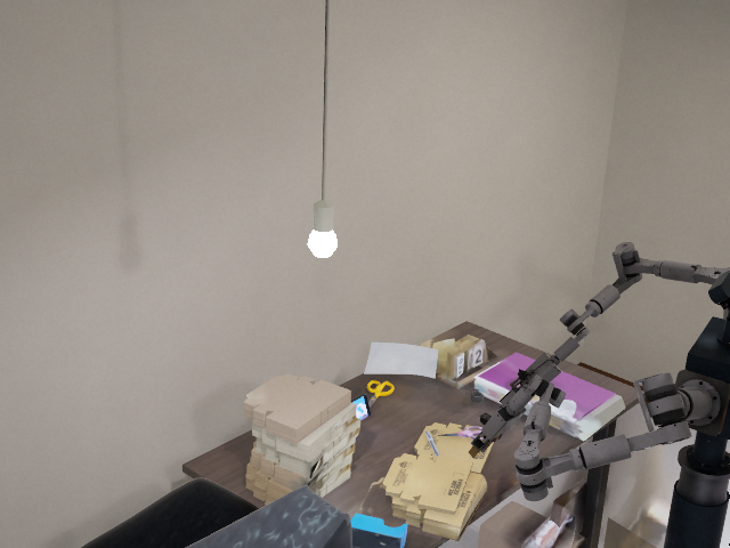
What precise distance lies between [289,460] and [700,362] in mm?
1129

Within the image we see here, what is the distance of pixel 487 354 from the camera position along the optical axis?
3870 millimetres

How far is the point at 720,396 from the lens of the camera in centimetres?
277.4

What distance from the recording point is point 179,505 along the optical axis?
287.8cm

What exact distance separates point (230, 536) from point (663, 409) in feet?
3.505

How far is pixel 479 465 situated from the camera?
3282 millimetres

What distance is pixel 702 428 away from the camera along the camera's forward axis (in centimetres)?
280.2

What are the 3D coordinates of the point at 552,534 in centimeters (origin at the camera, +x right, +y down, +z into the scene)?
(64.1, 89.0, 372.5)

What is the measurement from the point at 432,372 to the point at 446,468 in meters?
0.611

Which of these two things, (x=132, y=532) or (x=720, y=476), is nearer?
(x=132, y=532)

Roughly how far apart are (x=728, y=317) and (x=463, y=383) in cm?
106.0

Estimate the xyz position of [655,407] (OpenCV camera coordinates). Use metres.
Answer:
(0.702, 0.321, 2.639)

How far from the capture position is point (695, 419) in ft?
9.206

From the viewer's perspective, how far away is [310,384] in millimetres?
3126

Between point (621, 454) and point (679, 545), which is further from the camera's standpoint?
point (679, 545)

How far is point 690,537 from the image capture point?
3.114 meters

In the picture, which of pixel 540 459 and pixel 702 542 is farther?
pixel 702 542
